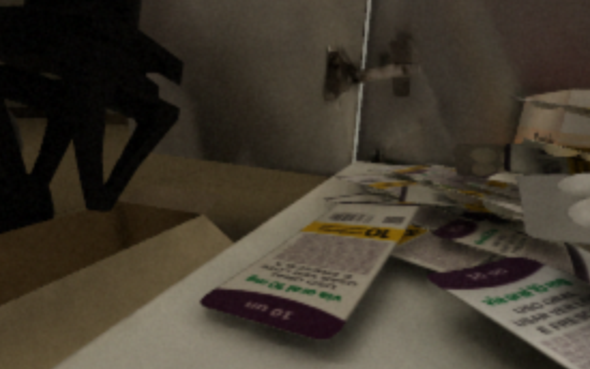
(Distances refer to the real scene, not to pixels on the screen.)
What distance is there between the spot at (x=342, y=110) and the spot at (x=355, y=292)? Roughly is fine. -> 31 cm.
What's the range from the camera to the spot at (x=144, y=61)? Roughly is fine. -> 24 cm.
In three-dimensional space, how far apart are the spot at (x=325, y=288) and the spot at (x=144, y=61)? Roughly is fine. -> 20 cm.
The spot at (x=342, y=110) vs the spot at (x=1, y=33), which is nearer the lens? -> The spot at (x=1, y=33).
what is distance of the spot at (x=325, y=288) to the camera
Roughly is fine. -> 10 cm.
